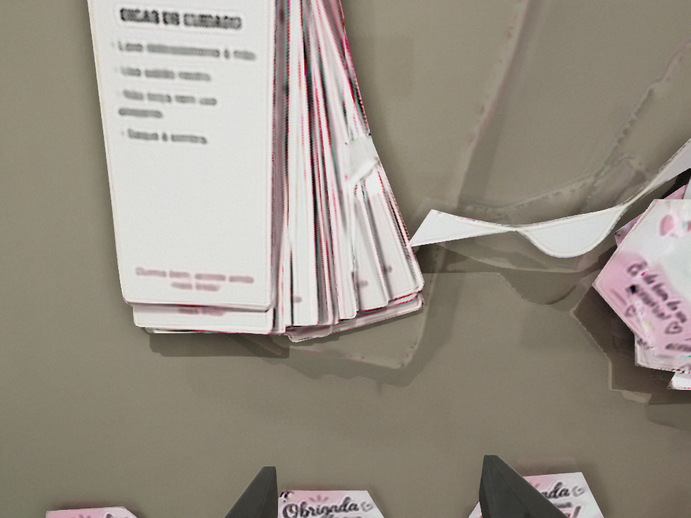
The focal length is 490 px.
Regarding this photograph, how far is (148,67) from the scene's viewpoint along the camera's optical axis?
117 millimetres

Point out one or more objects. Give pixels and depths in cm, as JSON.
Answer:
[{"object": "care card", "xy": [175, 245], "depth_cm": 13.4}, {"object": "wavy white paper scrap", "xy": [562, 237], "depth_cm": 13.0}]

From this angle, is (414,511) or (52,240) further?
(414,511)

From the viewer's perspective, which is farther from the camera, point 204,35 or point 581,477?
point 581,477

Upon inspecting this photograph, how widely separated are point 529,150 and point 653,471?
0.128m

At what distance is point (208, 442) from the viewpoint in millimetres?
173

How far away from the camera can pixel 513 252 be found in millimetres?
144

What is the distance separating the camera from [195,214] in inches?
5.16

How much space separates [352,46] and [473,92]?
33mm

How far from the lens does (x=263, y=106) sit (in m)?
0.120

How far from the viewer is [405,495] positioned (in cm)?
18.1

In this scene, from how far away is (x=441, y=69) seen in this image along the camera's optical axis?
125 mm

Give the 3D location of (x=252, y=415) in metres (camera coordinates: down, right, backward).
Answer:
(0.053, -0.032, -0.168)

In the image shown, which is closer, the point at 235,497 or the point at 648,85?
the point at 648,85

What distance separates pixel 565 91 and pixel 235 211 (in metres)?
0.091

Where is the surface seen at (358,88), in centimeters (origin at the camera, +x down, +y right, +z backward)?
(-4.3, 0.3, -12.5)

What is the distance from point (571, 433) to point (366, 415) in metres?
0.071

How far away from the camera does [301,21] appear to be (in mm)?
116
